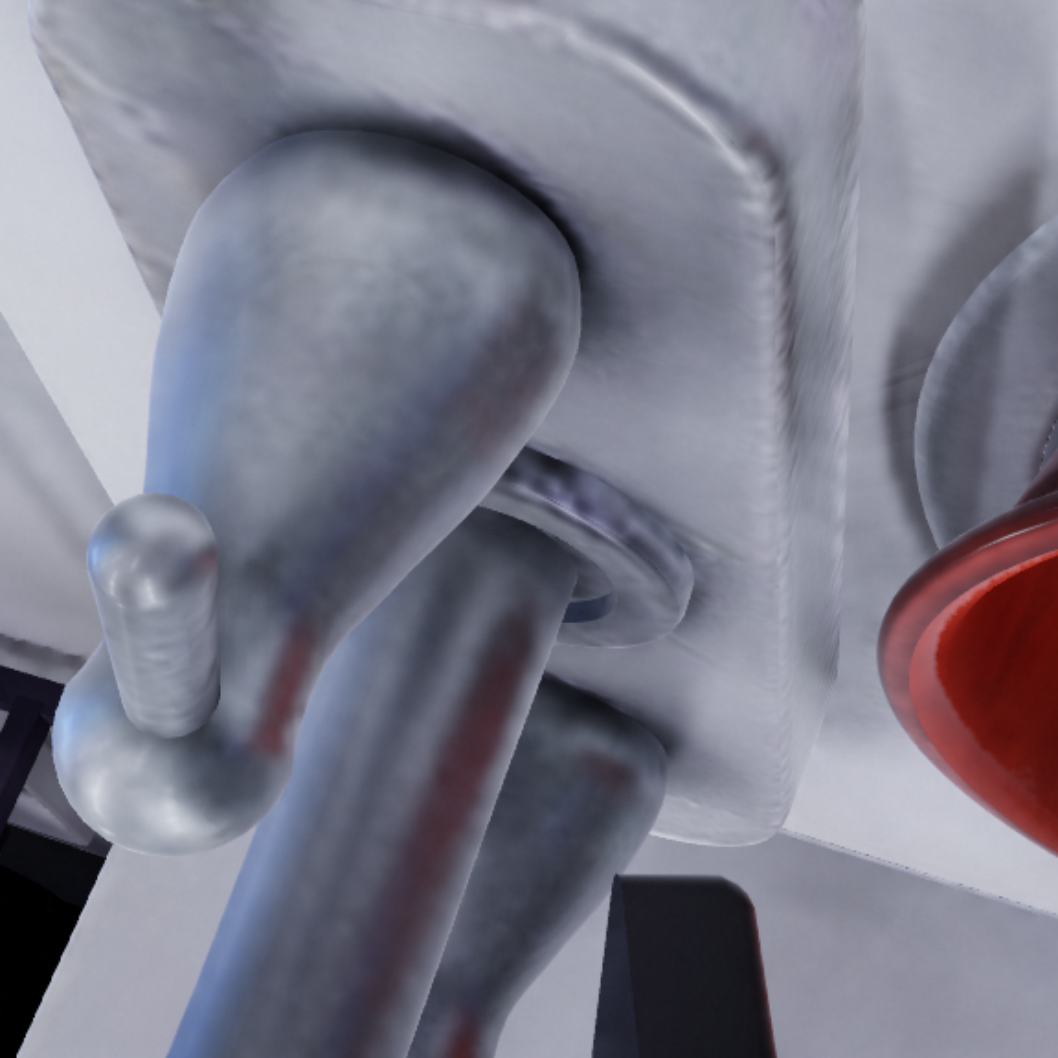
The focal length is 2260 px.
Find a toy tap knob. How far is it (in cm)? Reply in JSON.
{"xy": [221, 616], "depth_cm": 14.9}
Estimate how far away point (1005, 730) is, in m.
0.215
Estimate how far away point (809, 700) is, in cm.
24.3
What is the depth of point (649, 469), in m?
0.189
